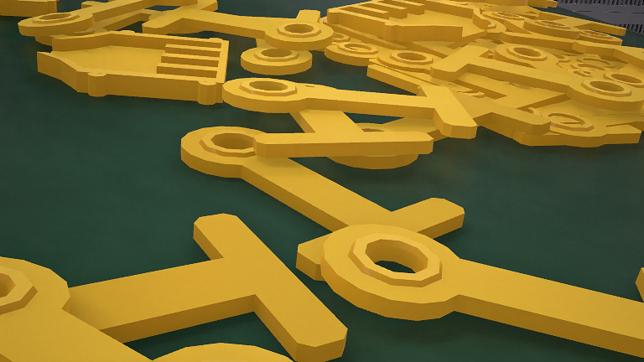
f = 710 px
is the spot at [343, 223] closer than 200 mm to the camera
yes

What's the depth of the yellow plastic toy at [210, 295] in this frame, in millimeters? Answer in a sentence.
Relative to the camera, the yellow plastic toy at [210, 295] sits at a depth of 89 mm.

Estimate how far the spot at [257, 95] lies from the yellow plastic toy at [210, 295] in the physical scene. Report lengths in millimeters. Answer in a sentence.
As the crow flies, the yellow plastic toy at [210, 295] to the spot at [257, 95] is 71 mm.

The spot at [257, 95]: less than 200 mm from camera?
yes

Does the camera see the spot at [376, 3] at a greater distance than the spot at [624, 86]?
yes

